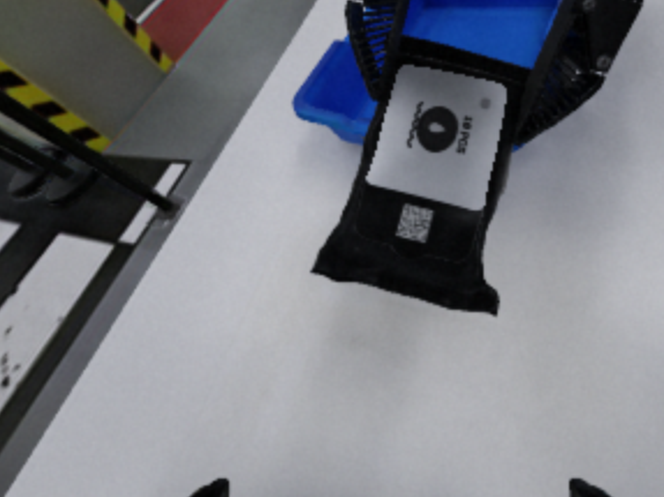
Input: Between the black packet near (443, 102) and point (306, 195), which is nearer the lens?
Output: Pretty sure it's the black packet near (443, 102).
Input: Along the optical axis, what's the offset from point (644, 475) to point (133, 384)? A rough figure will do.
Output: By about 18 centimeters.
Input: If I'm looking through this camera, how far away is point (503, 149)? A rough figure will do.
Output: Looks like 15 centimeters.
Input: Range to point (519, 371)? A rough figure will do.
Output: Point (519, 371) sits about 26 centimeters away.
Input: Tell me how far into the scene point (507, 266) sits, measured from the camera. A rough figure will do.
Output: Looks like 28 centimeters.
